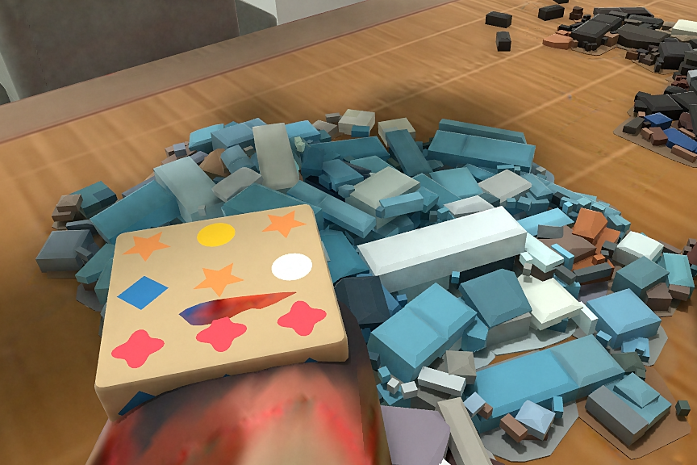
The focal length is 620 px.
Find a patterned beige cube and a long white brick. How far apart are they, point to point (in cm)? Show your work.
Patterned beige cube: at (179, 279), depth ~ 15.7 cm
Long white brick: at (421, 249), depth ~ 21.6 cm
Difference across the image ~ 6.7 cm
Depth difference = 21.6 - 15.7 = 5.9 cm
Total distance = sqrt(difference across the image**2 + depth difference**2) = sqrt(6.7**2 + 5.9**2) = 8.9 cm
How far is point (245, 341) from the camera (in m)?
0.140
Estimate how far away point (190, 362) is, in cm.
13.6
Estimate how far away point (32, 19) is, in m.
0.429
